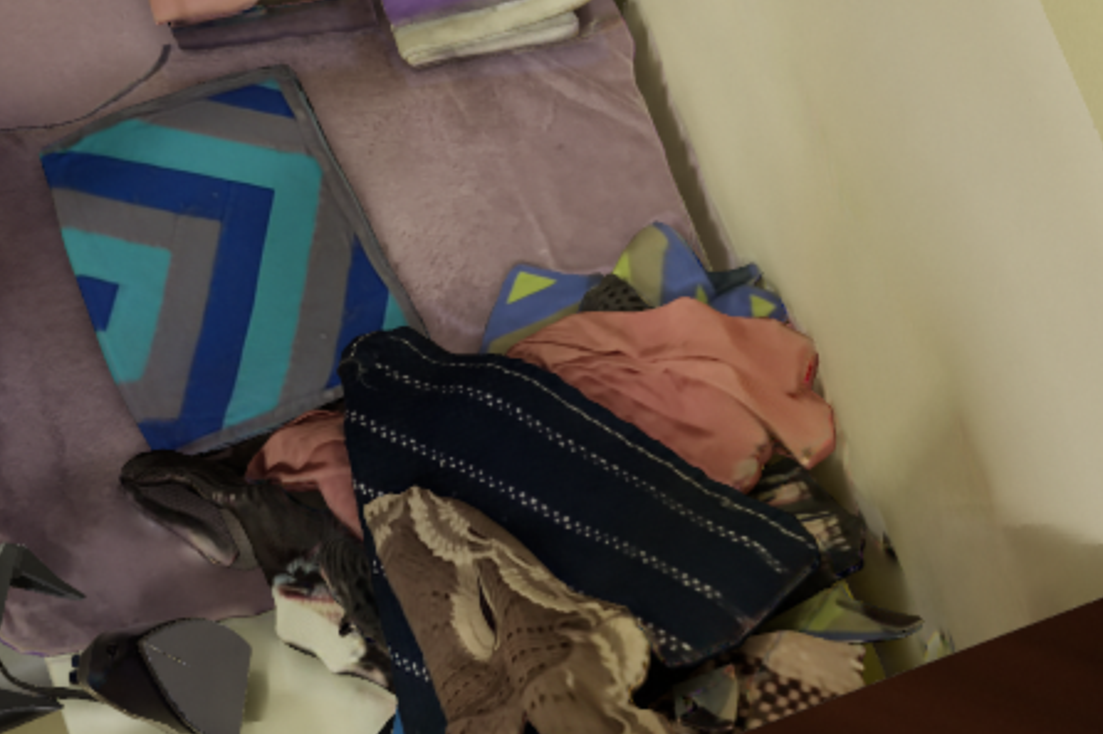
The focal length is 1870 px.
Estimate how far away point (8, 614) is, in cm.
171.4
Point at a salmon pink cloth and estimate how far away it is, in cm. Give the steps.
Position in the image: (678, 374)
Edges: (600, 311), (833, 451)
Span in the image = sqrt((833 - 600)**2 + (451 - 311)**2) = 272 px
Physical span ~ 25.2 cm
Distance = focal length * physical span / span in the image = 1870 * 25.2 / 272 = 173.2 cm
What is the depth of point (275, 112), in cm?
186.6
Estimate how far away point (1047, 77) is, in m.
1.143
